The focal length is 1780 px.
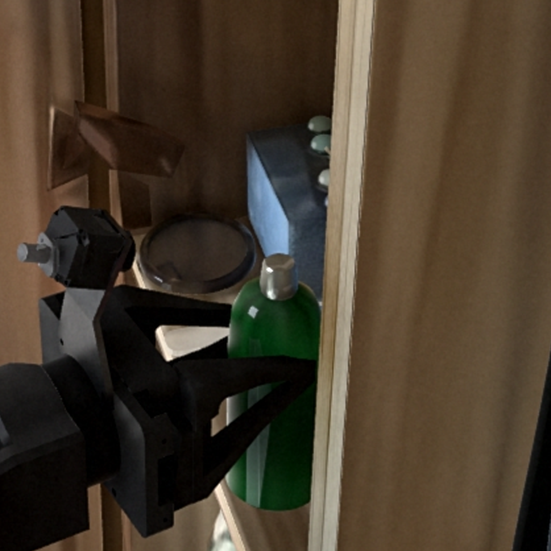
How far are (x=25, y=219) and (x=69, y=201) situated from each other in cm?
2.9

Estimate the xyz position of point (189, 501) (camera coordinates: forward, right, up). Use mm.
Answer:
(772, -37, -98)

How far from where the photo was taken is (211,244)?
3.580ft

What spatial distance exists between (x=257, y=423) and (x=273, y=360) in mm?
30

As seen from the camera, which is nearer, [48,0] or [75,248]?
[75,248]

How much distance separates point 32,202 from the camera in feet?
3.547

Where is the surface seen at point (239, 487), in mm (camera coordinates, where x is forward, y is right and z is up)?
(848, -17, -101)

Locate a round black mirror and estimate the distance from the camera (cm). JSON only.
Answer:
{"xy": [219, 256], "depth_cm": 108.3}

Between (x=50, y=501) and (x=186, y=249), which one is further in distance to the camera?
(x=186, y=249)

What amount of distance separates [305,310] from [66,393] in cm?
11.3

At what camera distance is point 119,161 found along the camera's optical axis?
106.0cm

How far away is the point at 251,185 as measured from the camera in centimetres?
110.4

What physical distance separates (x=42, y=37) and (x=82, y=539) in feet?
1.369

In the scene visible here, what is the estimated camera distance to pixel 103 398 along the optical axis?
2.430ft

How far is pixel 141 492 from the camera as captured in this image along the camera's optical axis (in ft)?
2.438

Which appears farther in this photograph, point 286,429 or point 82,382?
point 286,429

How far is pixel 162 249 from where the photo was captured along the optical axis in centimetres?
108.7

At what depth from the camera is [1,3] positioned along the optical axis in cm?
99.2
